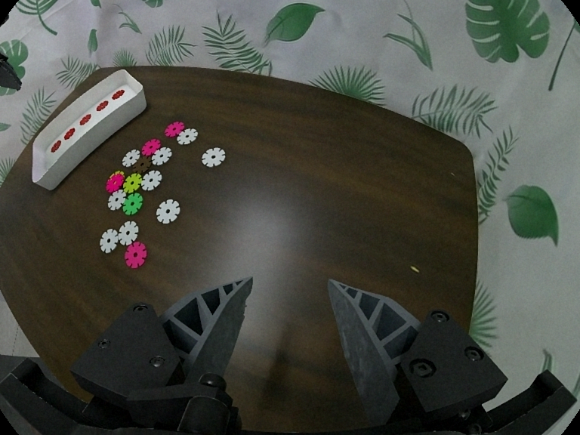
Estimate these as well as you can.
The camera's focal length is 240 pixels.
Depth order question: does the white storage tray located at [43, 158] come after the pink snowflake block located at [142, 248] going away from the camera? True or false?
true
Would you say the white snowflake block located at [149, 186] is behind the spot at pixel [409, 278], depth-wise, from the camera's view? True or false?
true
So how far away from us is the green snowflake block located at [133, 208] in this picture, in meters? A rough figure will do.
Somewhere near 0.26 meters.
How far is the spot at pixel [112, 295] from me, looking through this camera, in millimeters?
217 millimeters.
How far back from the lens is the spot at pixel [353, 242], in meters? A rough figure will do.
It's 0.26 meters away.
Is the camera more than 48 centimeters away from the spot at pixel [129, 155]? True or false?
false
